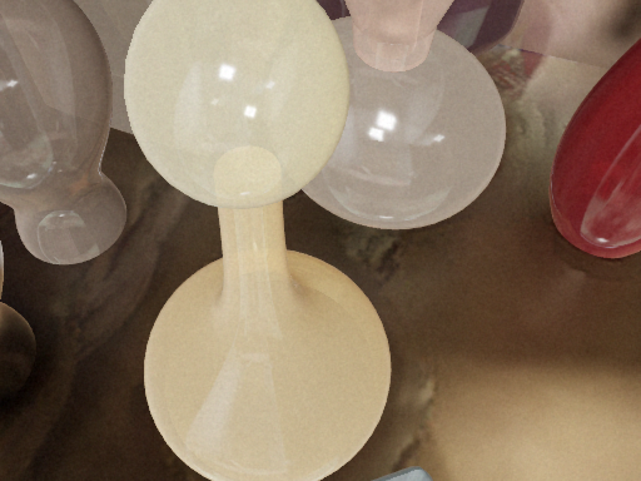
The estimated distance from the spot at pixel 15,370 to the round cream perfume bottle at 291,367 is 9.2 cm.
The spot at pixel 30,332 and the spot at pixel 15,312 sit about 0.8 cm from each other.
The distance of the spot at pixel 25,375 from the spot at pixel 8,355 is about 1.1 cm.
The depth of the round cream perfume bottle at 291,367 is 17.1 cm.
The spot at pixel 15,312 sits 21.4 cm from the camera.
